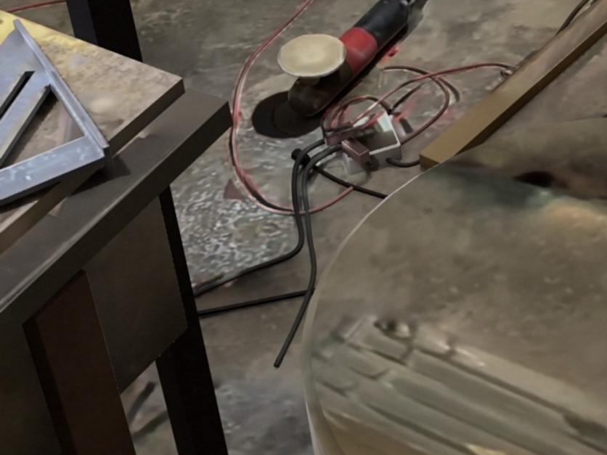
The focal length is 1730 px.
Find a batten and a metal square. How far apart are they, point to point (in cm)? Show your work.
Batten: pixel (542, 70), depth ≈ 258.2 cm
Metal square: pixel (30, 59), depth ≈ 126.0 cm
Offset across the image ≈ 52.4 cm
Depth offset = 258.2 − 126.0 = 132.2 cm
Straight-line distance = √(offset across the image² + depth offset²) = √(52.4² + 132.2²) = 142.2 cm
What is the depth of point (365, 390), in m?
1.161
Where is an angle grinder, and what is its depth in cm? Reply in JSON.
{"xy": [317, 73], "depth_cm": 251.7}
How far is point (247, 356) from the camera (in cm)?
223.2
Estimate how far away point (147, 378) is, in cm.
222.3
